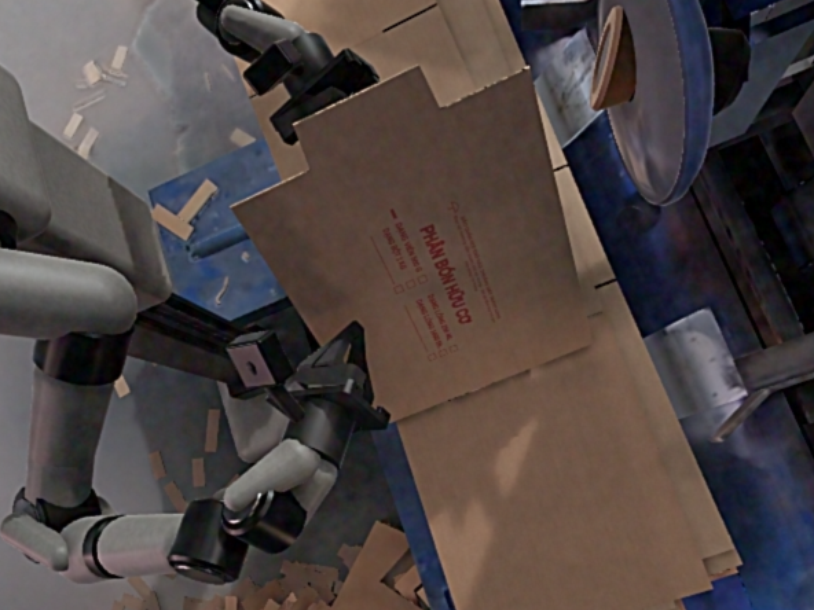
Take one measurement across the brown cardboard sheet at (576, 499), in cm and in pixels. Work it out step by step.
True size: about 27.0 cm
Edge pixels: (438, 554), (663, 465)
Size in pixels = sqrt((663 - 438)^2 + (554 - 465)^2) = 242 px
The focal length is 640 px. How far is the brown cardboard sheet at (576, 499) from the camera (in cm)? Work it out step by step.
Depth = focal length * true size / size in pixels = 640 * 27.0 / 242 = 71.4 cm
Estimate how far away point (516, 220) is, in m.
0.601
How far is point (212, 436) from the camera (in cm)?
190.7
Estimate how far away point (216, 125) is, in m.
2.036
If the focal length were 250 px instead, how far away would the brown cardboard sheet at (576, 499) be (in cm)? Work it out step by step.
Depth = focal length * true size / size in pixels = 250 * 27.0 / 242 = 27.9 cm
